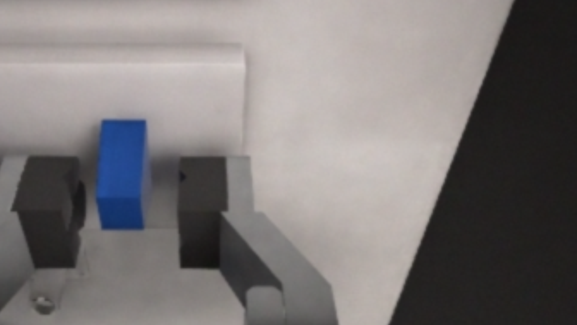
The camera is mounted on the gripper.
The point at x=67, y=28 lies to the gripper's left.
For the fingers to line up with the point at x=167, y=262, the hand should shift 0.2 inches right.
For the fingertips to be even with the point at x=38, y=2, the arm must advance 0.4 inches.
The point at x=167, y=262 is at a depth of 6.6 inches.
